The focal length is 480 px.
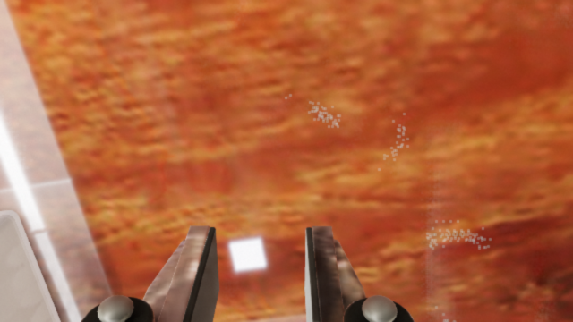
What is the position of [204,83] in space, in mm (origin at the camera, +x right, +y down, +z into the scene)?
(-34, -32, 201)

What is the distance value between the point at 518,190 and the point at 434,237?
0.143 feet

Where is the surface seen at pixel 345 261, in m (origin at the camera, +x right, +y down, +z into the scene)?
(0.014, 0.023, 0.111)

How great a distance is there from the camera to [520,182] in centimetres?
21.9

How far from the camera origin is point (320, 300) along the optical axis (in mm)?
96

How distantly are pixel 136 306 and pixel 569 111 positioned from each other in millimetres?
197

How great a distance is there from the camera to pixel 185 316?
9.2cm

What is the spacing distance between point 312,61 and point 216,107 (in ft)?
0.147

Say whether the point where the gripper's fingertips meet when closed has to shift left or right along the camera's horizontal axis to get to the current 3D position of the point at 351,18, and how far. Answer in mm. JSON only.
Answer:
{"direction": "right", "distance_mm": 32}

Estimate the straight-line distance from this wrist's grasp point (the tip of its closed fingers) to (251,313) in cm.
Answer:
13.2

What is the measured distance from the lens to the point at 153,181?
0.218 meters

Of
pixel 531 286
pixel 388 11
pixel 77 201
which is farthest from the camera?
pixel 531 286

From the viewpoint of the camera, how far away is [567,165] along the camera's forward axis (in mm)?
216

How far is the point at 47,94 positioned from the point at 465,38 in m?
0.174

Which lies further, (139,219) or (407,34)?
(139,219)

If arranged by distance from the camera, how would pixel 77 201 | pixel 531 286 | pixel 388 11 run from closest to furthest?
1. pixel 388 11
2. pixel 77 201
3. pixel 531 286

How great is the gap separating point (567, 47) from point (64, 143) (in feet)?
0.705

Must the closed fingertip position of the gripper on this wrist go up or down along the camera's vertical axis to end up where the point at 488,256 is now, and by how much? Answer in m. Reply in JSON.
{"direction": "down", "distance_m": 0.020}

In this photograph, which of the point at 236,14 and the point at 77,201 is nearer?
the point at 236,14

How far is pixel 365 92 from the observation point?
203mm

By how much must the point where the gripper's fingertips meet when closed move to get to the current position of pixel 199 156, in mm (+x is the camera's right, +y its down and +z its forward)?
(-32, -28, 87)

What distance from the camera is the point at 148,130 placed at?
208 mm

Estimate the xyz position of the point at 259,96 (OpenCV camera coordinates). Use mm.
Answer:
(-11, -27, 203)

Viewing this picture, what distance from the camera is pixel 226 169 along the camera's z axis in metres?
0.216

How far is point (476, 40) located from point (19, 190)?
0.209 m

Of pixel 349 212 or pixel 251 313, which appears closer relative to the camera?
pixel 349 212

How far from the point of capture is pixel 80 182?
0.217 meters
